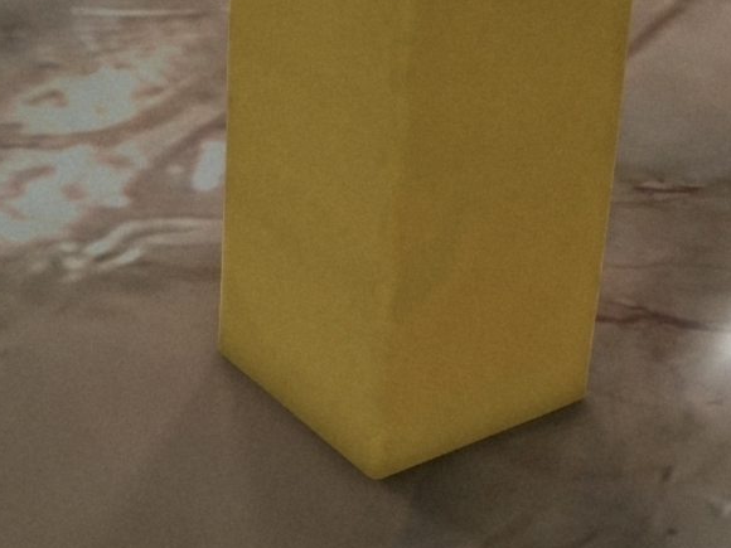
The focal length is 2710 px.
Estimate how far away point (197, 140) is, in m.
0.626
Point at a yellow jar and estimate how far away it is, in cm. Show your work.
Location: (474, 122)
Endpoints: (224, 173), (611, 194)
Size in pixels = √((611 - 224)² + (194 - 173)²) = 388 px
Real size ≈ 7.5 cm
Depth = focal length × real size / size in pixels = 2710 × 7.5 / 388 = 52.4 cm
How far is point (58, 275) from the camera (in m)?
0.573
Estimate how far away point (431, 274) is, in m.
0.499
